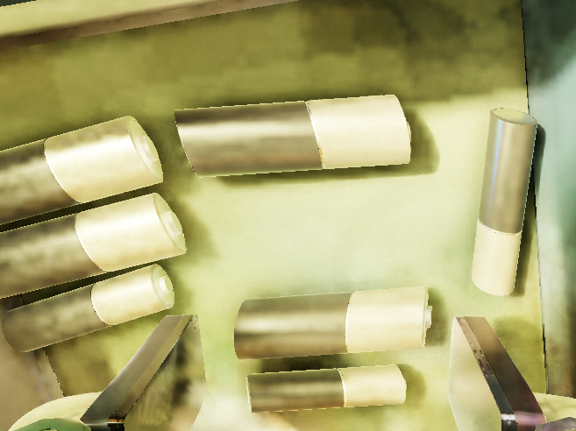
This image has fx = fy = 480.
Identify the one closer to the camera: the spot at x=12, y=328 or the small battery at x=510, y=151.
the small battery at x=510, y=151
Distance between the small battery at x=510, y=151 and the large battery at x=355, y=328 please
roughly 54 millimeters
closer to camera: the spot at x=16, y=375 or the large battery at x=355, y=328?
the large battery at x=355, y=328
